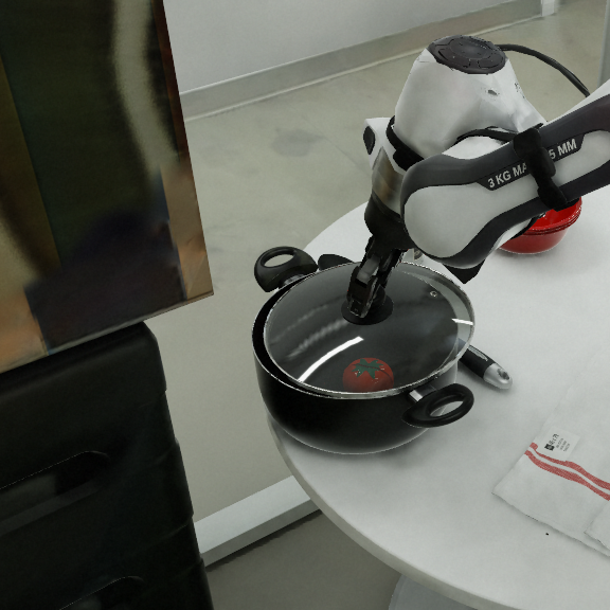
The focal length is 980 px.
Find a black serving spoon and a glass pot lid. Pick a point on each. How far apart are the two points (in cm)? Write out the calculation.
Black serving spoon: at (473, 355), depth: about 123.2 cm
Glass pot lid: at (339, 359), depth: about 107.7 cm
Offset across the image: about 15.8 cm
Depth offset = 123.2 - 107.7 = 15.5 cm
Total distance = sqrt(offset across the image^2 + depth offset^2) = sqrt(15.8^2 + 15.5^2) = 22.1 cm
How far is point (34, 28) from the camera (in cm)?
80.0
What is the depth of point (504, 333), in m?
1.31
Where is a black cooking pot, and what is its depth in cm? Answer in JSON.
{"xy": [315, 428], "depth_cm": 109.8}
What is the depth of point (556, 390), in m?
1.22
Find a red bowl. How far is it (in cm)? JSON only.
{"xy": [526, 245], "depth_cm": 141.1}
